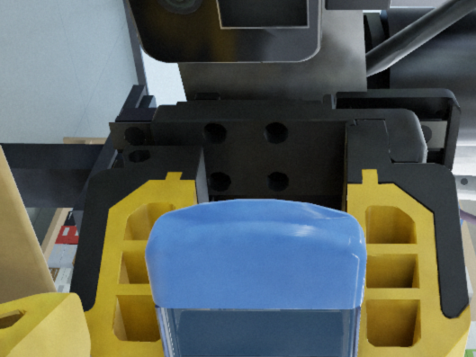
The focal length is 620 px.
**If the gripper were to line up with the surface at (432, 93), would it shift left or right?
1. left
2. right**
2

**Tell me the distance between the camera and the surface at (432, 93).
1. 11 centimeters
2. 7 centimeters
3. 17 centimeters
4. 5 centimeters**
3

